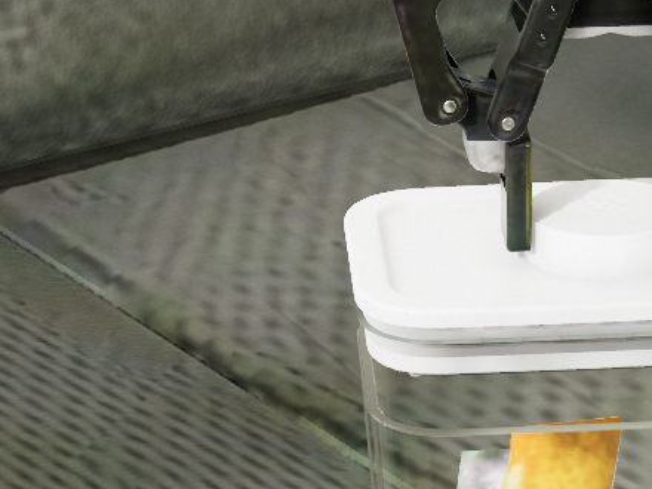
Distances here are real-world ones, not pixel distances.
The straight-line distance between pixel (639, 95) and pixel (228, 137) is 0.2 m.
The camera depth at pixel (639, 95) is 2.2 m.
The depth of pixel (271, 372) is 1.9 m.
